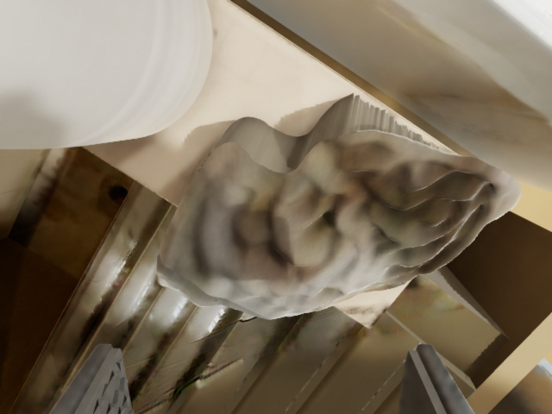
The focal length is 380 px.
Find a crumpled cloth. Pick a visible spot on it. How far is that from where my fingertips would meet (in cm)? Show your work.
Where the fingertips would meet: pixel (265, 384), depth ≈ 10.0 cm
Crumpled cloth: pixel (341, 225), depth ≈ 15.7 cm
Ahead = object depth − fingertip depth = 15.7 − 10.0 = 5.7 cm
Right of the fingertips ≈ 3.0 cm
Down from the fingertips ≈ -3.9 cm
Distance = √(ahead² + right² + down²) = √(5.7² + 3.0² + (-3.9)²) = 7.5 cm
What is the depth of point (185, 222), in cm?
15.9
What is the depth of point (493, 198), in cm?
16.3
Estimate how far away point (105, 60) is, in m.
0.094
